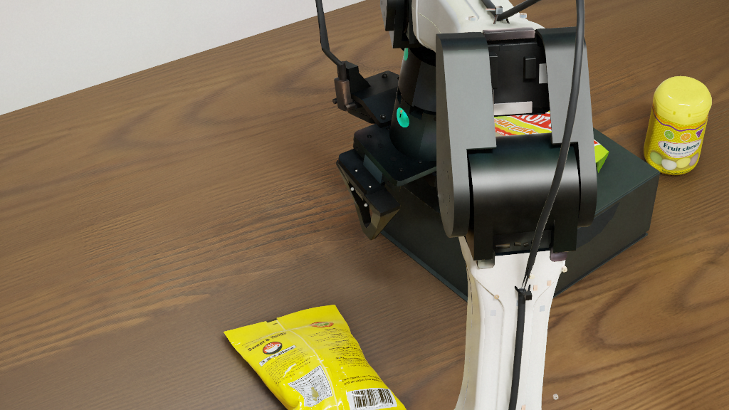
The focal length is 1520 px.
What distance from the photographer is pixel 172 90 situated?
1662mm

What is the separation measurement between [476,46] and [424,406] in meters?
0.493

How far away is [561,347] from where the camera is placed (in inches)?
54.83

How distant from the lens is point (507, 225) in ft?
3.086

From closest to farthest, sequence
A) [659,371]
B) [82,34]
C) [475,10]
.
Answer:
[475,10] → [659,371] → [82,34]

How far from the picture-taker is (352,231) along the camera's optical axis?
1.502 m

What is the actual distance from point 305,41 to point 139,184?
11.61 inches

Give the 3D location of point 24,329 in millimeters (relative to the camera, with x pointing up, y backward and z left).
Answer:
(-115, -1399, 313)

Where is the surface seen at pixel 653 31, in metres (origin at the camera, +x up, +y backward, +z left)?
(0.200, -1.754, -0.334)

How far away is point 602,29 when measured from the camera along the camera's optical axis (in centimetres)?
175.6

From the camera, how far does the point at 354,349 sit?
1.344 m

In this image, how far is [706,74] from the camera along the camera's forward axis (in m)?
1.696

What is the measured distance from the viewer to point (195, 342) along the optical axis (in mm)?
1391

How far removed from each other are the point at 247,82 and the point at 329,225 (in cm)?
24.8

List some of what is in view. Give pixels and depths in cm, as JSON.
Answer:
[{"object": "yellow cylindrical candy bottle", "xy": [679, 116], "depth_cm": 150.8}, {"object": "yellow snack bag", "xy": [298, 359], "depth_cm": 132.2}]

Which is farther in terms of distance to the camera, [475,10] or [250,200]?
[250,200]

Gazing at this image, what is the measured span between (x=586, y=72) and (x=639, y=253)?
0.580m

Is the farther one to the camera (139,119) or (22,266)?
(139,119)
